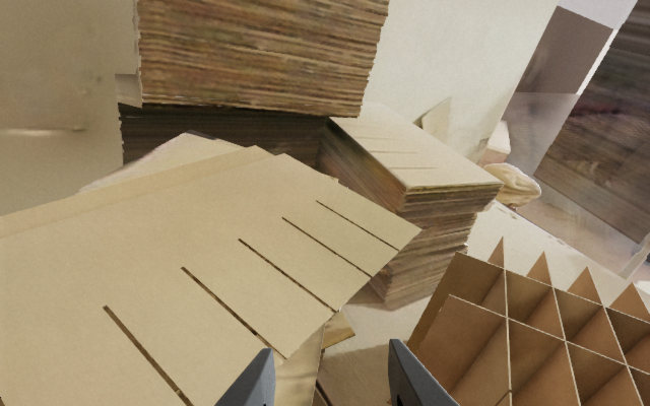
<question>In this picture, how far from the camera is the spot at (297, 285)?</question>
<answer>roughly 260 mm</answer>
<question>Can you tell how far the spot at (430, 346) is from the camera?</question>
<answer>roughly 374 mm</answer>
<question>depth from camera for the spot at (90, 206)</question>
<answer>roughly 287 mm</answer>
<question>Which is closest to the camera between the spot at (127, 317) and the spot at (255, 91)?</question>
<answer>the spot at (127, 317)</answer>
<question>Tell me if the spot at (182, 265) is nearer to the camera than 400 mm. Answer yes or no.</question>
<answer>yes</answer>
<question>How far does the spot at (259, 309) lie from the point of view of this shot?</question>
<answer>roughly 234 mm</answer>
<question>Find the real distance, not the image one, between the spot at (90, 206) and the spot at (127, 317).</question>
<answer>roughly 126 mm</answer>
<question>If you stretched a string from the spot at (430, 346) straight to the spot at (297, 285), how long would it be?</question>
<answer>roughly 199 mm</answer>
